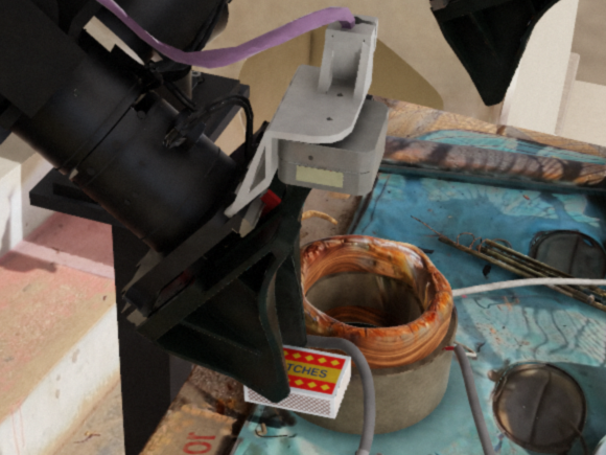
For this image, determine the depth of the grey cable near x=352, y=348. Measure in centimetres.
Answer:
62.9 centimeters
Range to the hammer near x=442, y=158, in centimetres?
Answer:
90.6 centimeters
Of point x=1, y=300 and point x=271, y=168, which one is farther from the camera?
Answer:
point x=1, y=300
What's the camera-distance offset of point x=326, y=425 beyond point x=183, y=66, in centimetres?
Answer:
17.3 centimeters
What's the straight distance from point x=544, y=124 over to the grey cable near x=352, y=348, in centimetres?
Answer:
135.2 centimeters
Based on this photo, what's the distance between point x=326, y=425 and the hammer near x=442, y=158, in centimetres?
Answer:
30.5 centimeters
What depth does the camera see point x=38, y=161 at, in centimetres?
Answer:
189.9 centimeters
